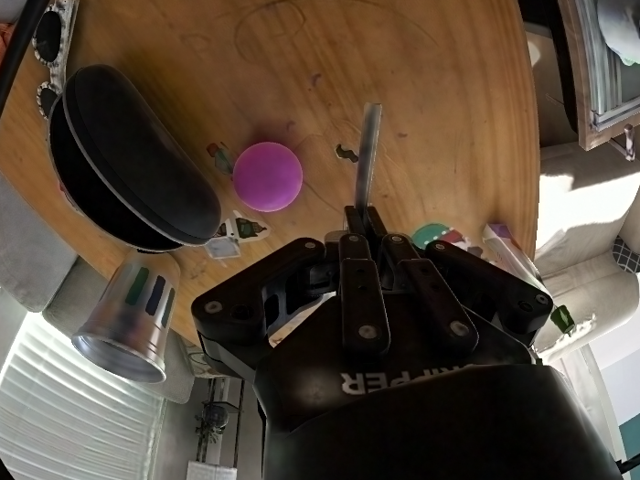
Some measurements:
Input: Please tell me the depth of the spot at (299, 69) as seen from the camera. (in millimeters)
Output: approximately 179 mm
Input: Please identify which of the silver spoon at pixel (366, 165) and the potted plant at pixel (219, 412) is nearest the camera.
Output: the silver spoon
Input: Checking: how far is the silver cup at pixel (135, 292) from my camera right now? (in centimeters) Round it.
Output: approximately 24 cm
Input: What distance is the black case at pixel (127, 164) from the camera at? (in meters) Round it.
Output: approximately 0.14 m
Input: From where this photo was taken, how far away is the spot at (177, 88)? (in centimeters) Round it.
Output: approximately 18 cm
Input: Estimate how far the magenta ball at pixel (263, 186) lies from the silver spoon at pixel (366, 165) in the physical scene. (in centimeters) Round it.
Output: approximately 7 cm
